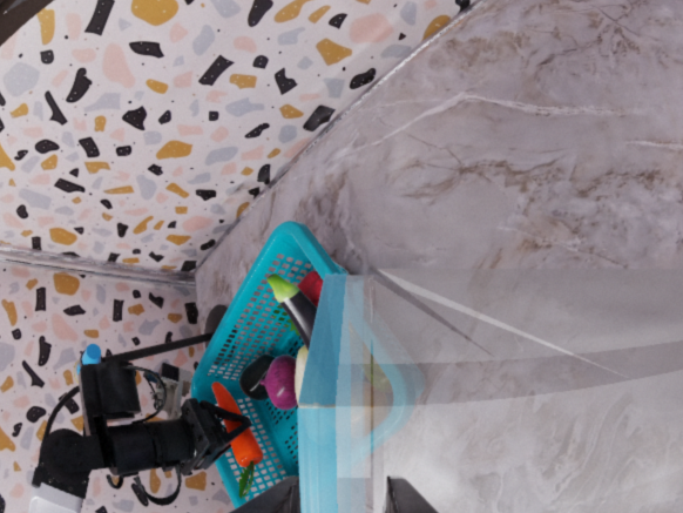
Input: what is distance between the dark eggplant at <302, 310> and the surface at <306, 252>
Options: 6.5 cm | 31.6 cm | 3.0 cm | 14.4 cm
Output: 6.5 cm
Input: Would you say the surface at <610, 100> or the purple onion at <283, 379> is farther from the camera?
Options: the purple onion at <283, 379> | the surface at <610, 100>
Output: the purple onion at <283, 379>
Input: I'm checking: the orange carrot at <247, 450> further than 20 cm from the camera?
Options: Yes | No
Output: Yes
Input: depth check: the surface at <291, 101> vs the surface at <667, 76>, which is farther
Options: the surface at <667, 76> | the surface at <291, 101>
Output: the surface at <291, 101>
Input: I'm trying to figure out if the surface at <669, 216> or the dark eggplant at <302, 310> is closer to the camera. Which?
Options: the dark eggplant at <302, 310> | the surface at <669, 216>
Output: the surface at <669, 216>
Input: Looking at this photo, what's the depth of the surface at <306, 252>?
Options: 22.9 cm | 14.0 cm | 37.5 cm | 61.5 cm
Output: 37.5 cm
